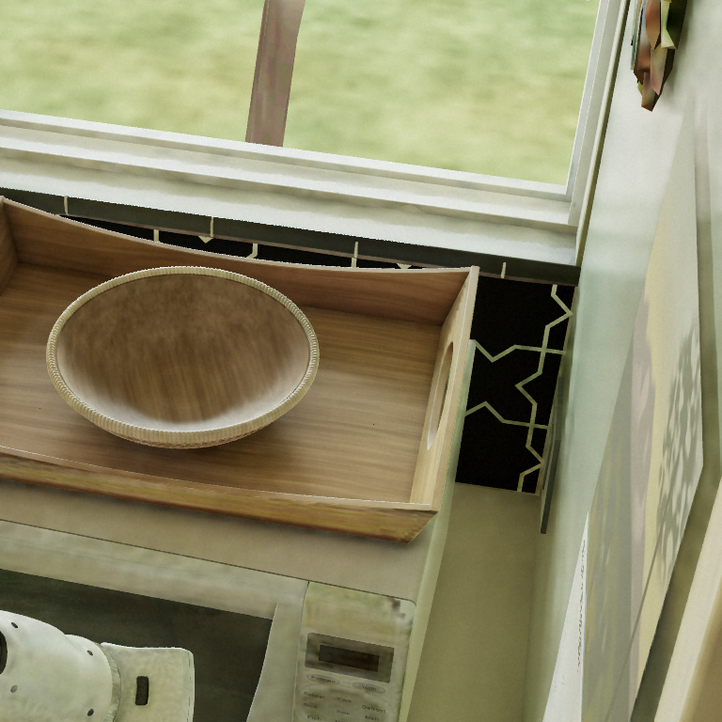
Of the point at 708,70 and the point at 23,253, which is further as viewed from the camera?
the point at 23,253

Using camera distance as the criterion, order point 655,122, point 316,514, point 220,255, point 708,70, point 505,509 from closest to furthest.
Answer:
point 708,70, point 655,122, point 316,514, point 220,255, point 505,509

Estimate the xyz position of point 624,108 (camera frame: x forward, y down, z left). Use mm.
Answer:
(1466, -219, -229)

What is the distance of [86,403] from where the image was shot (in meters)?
1.516

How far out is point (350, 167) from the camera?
6.175 ft

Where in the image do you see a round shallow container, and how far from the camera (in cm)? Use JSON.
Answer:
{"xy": [138, 381], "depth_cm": 159.7}

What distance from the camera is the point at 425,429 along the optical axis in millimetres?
1579

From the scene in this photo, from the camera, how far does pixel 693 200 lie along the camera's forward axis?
2.662ft

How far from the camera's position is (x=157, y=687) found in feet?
4.014

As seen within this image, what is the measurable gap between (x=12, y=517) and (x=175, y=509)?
0.141 metres

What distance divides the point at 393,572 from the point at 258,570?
115 millimetres

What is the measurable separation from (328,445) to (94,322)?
10.09 inches

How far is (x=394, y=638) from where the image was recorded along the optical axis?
4.670 feet

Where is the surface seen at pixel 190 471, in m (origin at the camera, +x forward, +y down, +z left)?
(1.523, 0.099, 0.154)

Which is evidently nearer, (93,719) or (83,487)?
(93,719)

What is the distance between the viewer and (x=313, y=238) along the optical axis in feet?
5.897

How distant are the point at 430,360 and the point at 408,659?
1.084 ft

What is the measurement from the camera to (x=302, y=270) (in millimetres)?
1711
